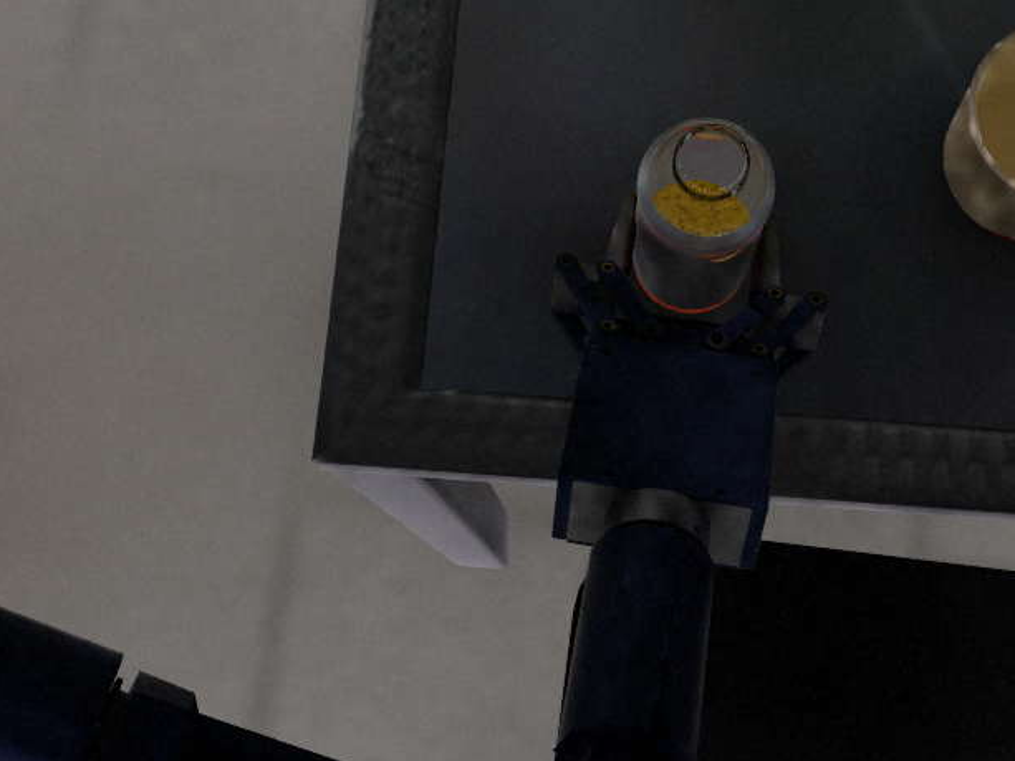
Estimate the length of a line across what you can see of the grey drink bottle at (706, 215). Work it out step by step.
Actual size ≈ 5.9 cm
Endpoints: (635, 211), (766, 219)
Apparent size = sqrt((766 - 635)^2 + (219 - 211)^2) = 131 px
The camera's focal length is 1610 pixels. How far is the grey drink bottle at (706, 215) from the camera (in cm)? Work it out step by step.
Distance from the camera = focal length * actual size / apparent size = 1610 * 5.9 / 131 = 72.5 cm
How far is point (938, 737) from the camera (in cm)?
113.1
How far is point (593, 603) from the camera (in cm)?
58.2
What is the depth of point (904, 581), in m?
1.16
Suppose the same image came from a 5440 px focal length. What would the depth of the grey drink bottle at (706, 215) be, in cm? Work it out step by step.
Distance from the camera = focal length * actual size / apparent size = 5440 * 5.9 / 131 = 245.0 cm
